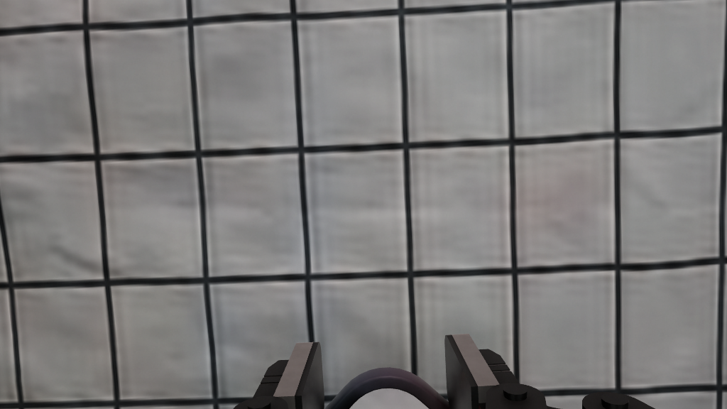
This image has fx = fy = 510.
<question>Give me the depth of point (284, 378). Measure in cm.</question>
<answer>Depth: 13 centimetres.</answer>
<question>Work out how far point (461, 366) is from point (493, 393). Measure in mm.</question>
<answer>I get 18 millimetres.</answer>
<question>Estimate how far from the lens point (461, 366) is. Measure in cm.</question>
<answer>Around 13 centimetres.</answer>
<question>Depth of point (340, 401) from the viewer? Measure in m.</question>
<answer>Around 0.15 metres.</answer>
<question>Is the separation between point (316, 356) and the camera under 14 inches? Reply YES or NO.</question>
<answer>YES</answer>
